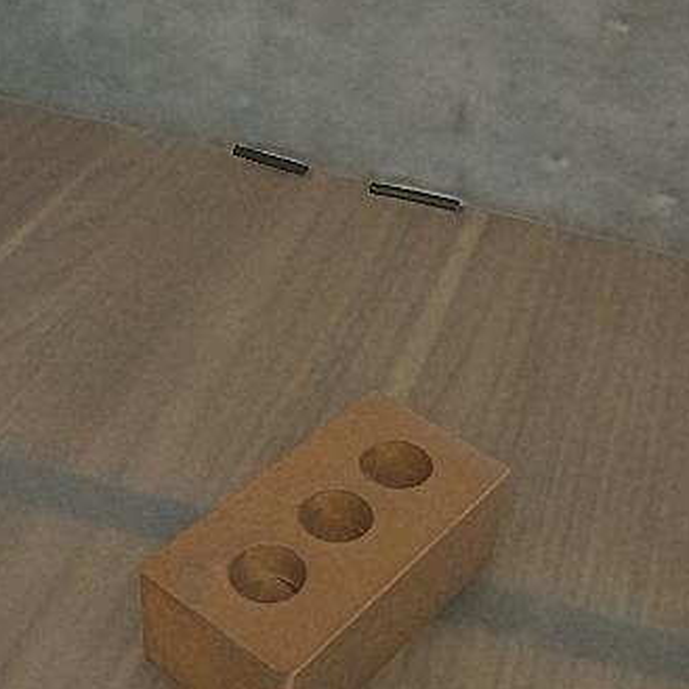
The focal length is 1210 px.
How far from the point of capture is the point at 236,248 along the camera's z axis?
509 mm

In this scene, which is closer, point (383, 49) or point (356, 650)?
point (356, 650)

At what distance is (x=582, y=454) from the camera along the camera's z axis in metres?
0.424

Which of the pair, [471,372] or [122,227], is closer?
[471,372]

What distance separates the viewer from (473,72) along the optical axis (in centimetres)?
51.0

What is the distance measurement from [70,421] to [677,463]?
213mm

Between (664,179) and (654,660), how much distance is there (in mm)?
229

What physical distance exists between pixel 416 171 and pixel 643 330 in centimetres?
13.0

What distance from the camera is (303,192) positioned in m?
0.547

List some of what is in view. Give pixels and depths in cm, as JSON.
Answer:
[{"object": "orange brown block", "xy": [248, 622], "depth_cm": 30.9}]

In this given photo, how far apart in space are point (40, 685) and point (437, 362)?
0.629 feet

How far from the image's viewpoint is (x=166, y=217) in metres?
0.524

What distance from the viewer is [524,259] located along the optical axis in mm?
518

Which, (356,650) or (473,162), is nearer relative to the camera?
(356,650)

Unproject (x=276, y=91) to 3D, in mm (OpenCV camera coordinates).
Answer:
(-30, -113, 546)

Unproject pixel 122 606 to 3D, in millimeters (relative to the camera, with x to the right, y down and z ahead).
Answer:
(-65, 77, 360)

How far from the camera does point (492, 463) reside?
1.186ft

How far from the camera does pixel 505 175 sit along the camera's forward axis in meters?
0.532
